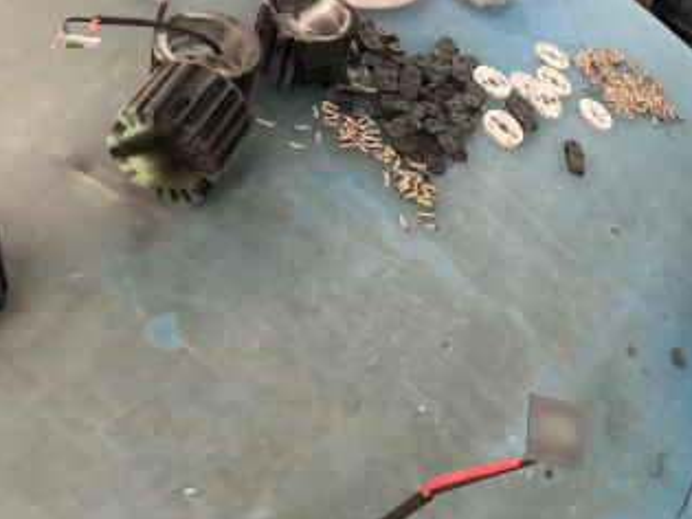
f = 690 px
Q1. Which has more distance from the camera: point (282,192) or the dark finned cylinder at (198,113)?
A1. point (282,192)

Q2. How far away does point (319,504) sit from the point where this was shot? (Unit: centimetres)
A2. 24.2

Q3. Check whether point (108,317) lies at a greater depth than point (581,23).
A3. Nope.

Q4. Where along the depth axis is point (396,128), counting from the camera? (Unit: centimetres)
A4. 35.0

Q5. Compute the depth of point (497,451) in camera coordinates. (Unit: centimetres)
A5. 27.8

